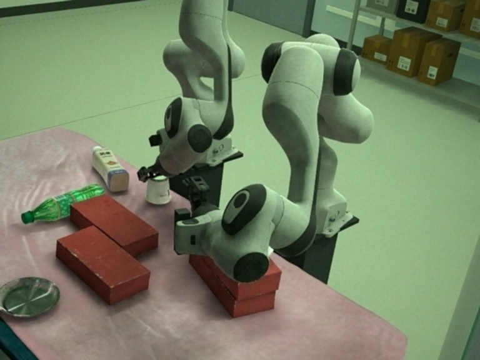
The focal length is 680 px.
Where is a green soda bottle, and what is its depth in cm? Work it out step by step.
Position in the image: (51, 209)
Edges: (31, 216), (104, 192)
Apparent size = √((104 - 31)² + (216 - 192)²) = 77 px
Physical size ≈ 21.3 cm
Distance = focal length · physical size / apparent size = 680 · 21.3 / 77 = 188.1 cm
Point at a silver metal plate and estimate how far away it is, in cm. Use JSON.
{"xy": [15, 292], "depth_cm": 154.5}
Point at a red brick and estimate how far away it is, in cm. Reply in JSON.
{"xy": [247, 305], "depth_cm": 155.2}
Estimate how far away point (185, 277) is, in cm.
167.0
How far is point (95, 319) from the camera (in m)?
1.50
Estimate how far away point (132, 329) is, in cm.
148.3
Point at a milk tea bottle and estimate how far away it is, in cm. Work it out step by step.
Position in the image: (116, 181)
Edges: (101, 175), (119, 163)
Apparent size = √((119 - 101)² + (175 - 163)²) = 22 px
Physical size ≈ 6.5 cm
Distance = focal length · physical size / apparent size = 680 · 6.5 / 22 = 200.9 cm
